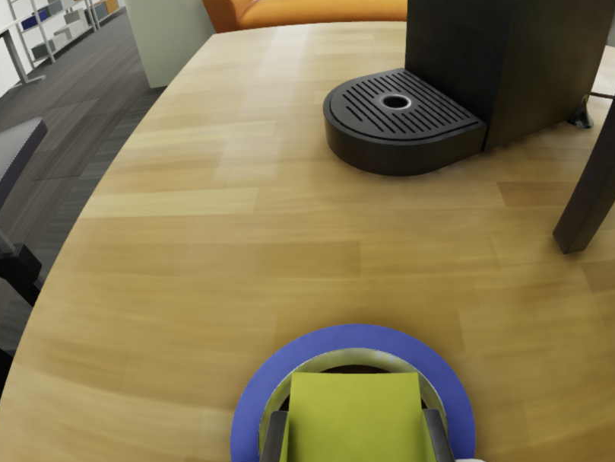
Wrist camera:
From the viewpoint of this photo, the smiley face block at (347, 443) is 4.7 inches away.
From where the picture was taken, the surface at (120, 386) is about 6.8 inches away.
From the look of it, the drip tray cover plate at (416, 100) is 10.6 inches from the camera.
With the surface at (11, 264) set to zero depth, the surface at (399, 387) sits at -6.7 inches.
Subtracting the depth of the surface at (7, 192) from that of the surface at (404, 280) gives -4.8 inches.
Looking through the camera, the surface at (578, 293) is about 6.9 inches away.
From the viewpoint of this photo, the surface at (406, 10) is 58.6 inches away.
